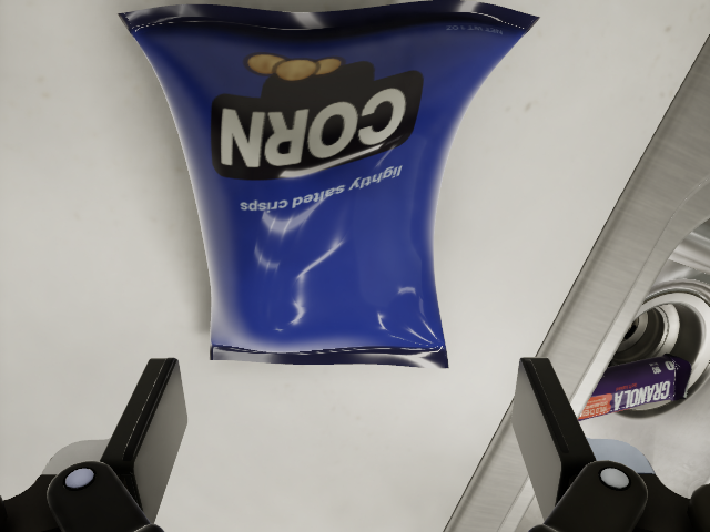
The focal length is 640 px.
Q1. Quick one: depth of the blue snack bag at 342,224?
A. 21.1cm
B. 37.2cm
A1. A.

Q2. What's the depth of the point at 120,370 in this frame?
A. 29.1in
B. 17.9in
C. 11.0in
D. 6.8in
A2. C.

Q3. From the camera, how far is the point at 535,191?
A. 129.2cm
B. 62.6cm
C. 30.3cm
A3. C.

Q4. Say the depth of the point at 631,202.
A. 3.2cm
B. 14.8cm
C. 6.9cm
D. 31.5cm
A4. D.

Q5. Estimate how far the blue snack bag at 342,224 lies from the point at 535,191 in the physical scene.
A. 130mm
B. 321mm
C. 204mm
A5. A.

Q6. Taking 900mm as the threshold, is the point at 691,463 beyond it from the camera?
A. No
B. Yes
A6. A.

